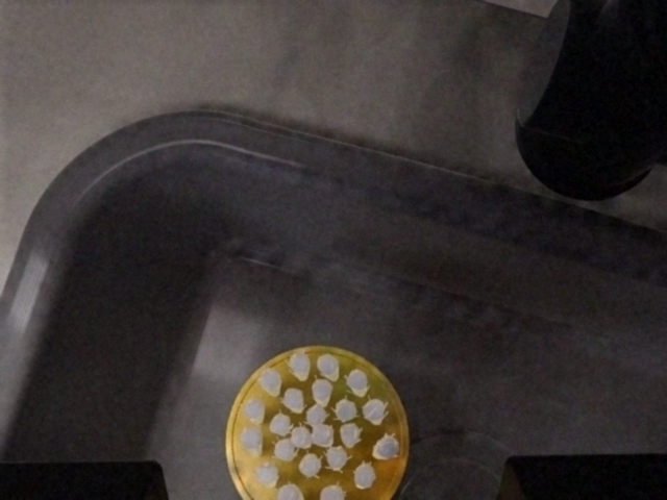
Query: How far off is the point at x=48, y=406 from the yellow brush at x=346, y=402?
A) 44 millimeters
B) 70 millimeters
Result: B
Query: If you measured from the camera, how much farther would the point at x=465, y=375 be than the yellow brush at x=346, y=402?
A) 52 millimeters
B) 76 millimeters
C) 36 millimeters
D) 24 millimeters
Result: B
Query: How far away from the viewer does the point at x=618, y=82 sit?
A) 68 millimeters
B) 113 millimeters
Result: B
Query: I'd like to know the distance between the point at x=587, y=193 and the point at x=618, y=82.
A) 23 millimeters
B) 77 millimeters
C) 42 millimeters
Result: C
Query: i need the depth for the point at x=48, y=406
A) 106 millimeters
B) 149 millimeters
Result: B
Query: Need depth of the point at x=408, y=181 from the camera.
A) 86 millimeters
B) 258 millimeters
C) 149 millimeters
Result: C
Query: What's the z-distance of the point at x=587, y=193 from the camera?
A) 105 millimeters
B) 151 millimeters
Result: B
